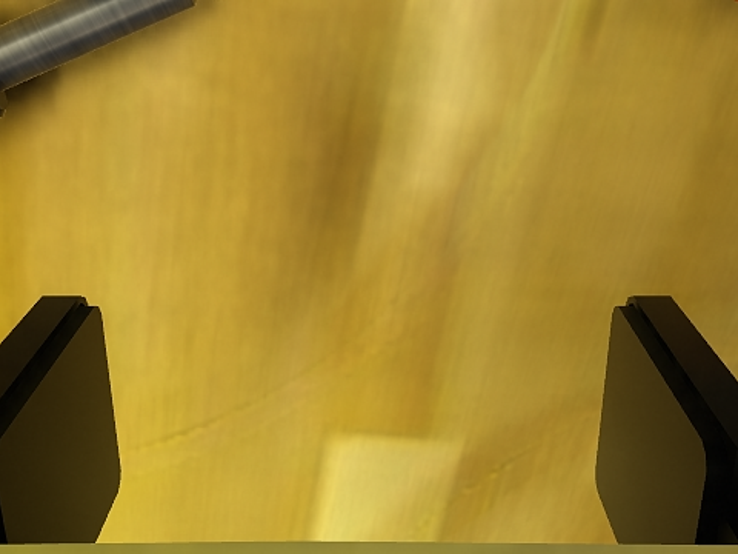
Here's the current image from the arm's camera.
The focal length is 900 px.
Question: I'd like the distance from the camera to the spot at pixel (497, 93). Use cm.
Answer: 18.5 centimeters

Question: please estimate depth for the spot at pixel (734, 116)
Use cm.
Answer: 19.5 centimeters

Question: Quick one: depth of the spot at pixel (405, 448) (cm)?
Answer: 22.9 centimeters

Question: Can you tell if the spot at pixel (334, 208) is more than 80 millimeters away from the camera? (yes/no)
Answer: yes

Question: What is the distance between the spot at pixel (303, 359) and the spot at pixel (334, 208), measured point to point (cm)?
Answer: 3.9 centimeters

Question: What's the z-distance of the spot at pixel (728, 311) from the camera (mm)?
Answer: 222 millimeters

